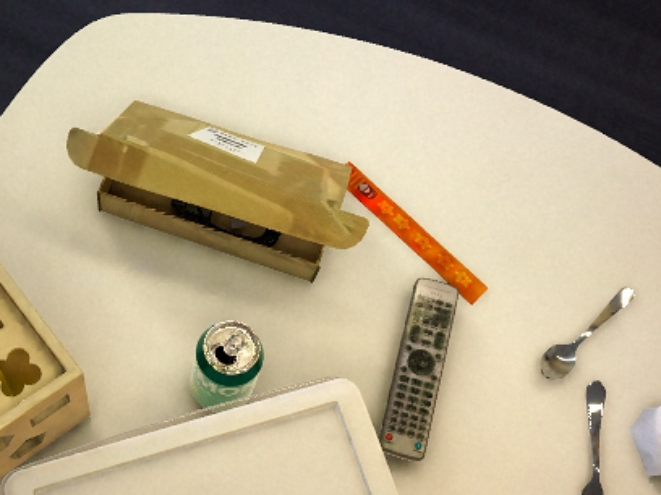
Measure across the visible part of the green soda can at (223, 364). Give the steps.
Real size ~ 6.4 cm
Endpoints: (194, 359), (260, 371)
Size in the image = sqrt((260 - 194)**2 + (371 - 359)**2) = 67 px
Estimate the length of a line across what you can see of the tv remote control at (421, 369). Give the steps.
Real size ~ 5.1 cm
Endpoints: (395, 364), (442, 374)
Size in the image = sqrt((442 - 395)**2 + (374 - 364)**2) = 48 px
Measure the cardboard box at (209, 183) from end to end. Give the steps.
Real size ~ 32.2 cm
Endpoints: (68, 136), (364, 235)
Size in the image = sqrt((364 - 68)**2 + (235 - 136)**2) = 312 px
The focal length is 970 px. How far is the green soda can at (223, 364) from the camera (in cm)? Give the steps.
Distance from the camera = focal length * real size / size in the image = 970 * 6.4 / 67 = 92.7 cm
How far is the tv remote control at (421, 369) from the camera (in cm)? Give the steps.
Distance from the camera = focal length * real size / size in the image = 970 * 5.1 / 48 = 103.1 cm
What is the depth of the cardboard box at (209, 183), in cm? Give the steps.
Distance from the camera = focal length * real size / size in the image = 970 * 32.2 / 312 = 100.1 cm
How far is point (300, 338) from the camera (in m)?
1.054
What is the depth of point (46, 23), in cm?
207.8
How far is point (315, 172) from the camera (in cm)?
104.9
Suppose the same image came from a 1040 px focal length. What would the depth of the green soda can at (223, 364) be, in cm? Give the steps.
Distance from the camera = focal length * real size / size in the image = 1040 * 6.4 / 67 = 99.3 cm
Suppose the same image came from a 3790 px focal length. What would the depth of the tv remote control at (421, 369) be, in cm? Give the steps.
Distance from the camera = focal length * real size / size in the image = 3790 * 5.1 / 48 = 402.7 cm
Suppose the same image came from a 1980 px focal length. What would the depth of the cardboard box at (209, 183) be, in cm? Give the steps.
Distance from the camera = focal length * real size / size in the image = 1980 * 32.2 / 312 = 204.3 cm
